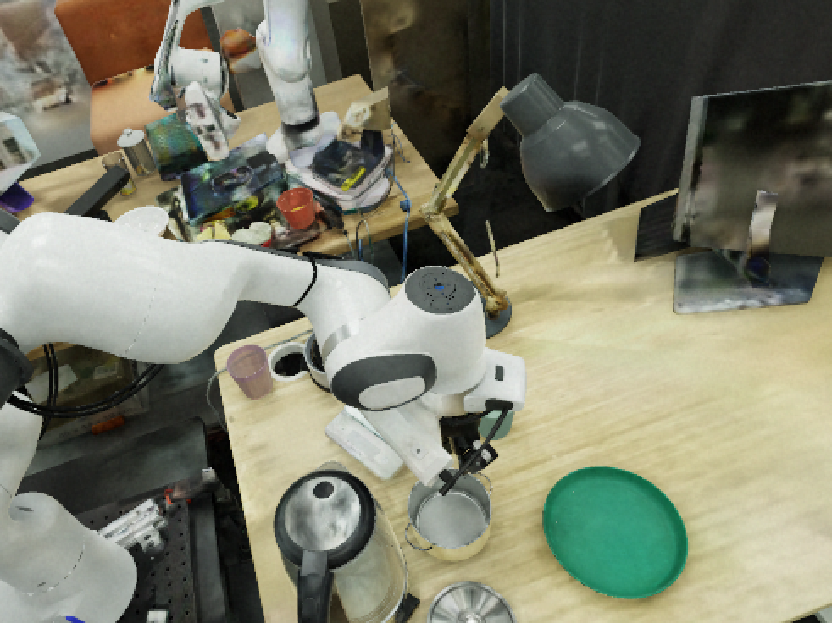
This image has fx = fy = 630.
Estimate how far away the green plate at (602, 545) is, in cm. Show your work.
Actual size ≈ 17.9 cm
Opposite edges: (588, 587), (642, 477)
Size in the image = √((642 - 588)² + (587 - 477)²) = 123 px
Distance = focal length · actual size / size in the image = 630 · 17.9 / 123 = 91.7 cm
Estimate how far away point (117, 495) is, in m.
1.167
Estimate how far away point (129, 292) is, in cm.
50.1
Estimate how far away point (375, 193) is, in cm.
164.0
